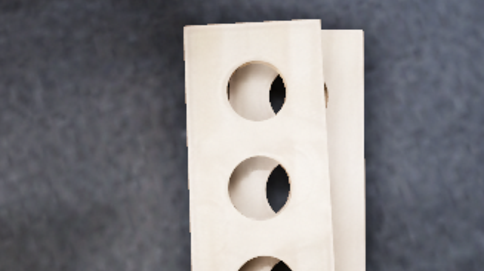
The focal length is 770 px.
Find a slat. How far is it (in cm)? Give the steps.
Pixel: (216, 61)
Edges: (189, 199), (329, 191)
Size in pixels = √((329 − 189)² + (199 − 191)²) = 140 px
Real size ≈ 2.8 cm
Distance = focal length × real size ÷ size in pixels = 770 × 2.8 ÷ 140 = 15.4 cm
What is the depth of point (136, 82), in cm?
17.0
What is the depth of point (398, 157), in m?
0.17
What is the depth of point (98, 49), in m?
0.17
